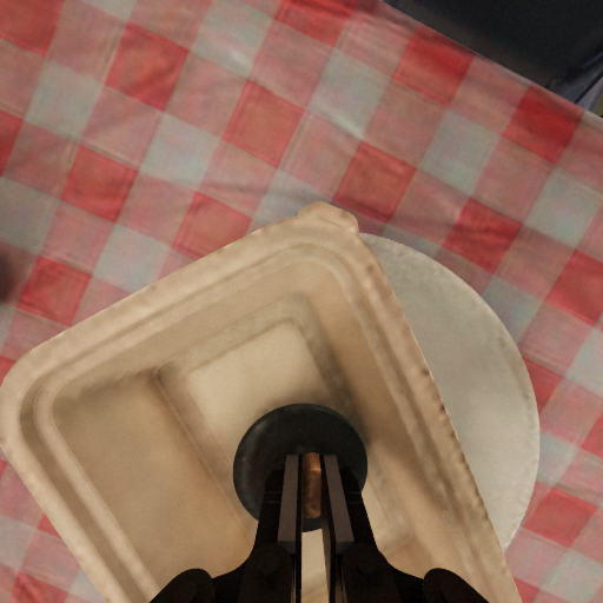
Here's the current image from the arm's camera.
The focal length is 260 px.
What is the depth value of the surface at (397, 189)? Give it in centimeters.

13.0 cm

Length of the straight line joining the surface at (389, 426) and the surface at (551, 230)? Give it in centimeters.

13.2 cm

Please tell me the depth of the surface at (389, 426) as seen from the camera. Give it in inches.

3.9 in

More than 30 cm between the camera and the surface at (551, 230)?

no

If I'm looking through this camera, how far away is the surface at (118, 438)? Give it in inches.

3.7 in

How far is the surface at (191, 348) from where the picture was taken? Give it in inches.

4.6 in

